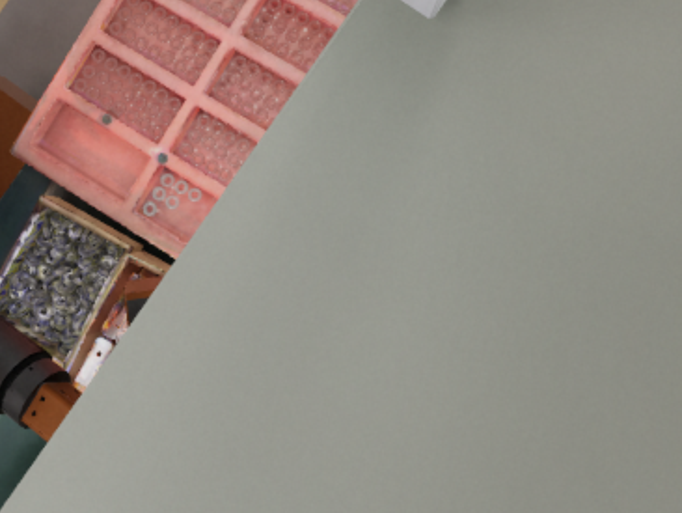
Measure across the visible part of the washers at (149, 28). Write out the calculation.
Real size ≈ 12.8 cm
Edges: (117, 9), (206, 63)
Apparent size = √((206 - 117)² + (63 - 9)²) = 104 px
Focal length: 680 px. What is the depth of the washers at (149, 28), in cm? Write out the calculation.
Distance = focal length × real size / apparent size = 680 × 12.8 / 104 = 83.7 cm
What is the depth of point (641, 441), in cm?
33.7
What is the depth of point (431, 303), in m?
0.348
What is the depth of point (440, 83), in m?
0.353
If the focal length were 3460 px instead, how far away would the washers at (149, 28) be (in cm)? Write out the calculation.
Distance = focal length × real size / apparent size = 3460 × 12.8 / 104 = 425.8 cm
